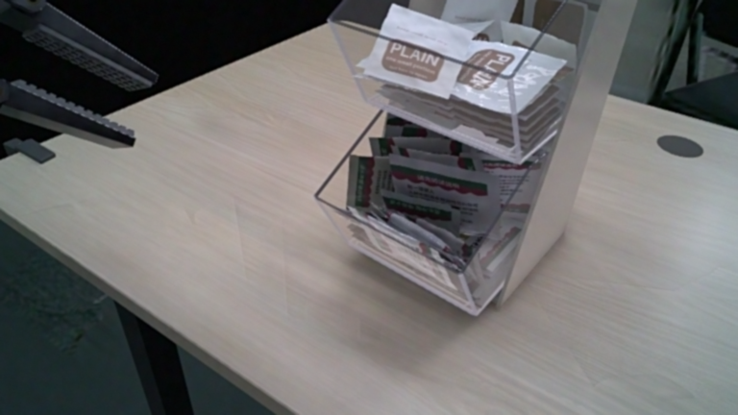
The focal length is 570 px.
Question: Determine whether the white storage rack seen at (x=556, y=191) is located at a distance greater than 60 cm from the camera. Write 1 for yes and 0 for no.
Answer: 0

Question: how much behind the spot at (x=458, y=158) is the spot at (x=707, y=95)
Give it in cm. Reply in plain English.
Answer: About 94.3 cm.

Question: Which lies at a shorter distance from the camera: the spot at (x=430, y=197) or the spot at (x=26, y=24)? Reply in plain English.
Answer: It's the spot at (x=26, y=24).

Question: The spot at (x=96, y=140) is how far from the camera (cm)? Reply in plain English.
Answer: The depth is 27.6 cm.

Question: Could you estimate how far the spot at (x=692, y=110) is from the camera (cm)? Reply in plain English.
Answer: Maybe 135.3 cm.

